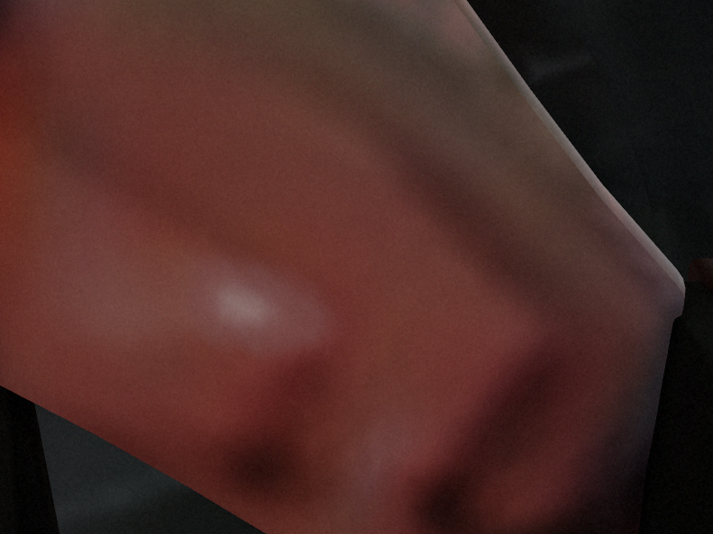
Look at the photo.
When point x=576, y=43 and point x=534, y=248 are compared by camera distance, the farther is point x=576, y=43.
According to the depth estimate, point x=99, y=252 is 54 mm from the camera.
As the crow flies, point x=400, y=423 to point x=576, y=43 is 72 mm.
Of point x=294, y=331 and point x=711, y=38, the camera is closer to point x=294, y=331.
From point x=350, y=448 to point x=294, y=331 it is 8 mm.
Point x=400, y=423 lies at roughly 60 mm from the camera.
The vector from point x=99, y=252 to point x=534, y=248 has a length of 22 mm.
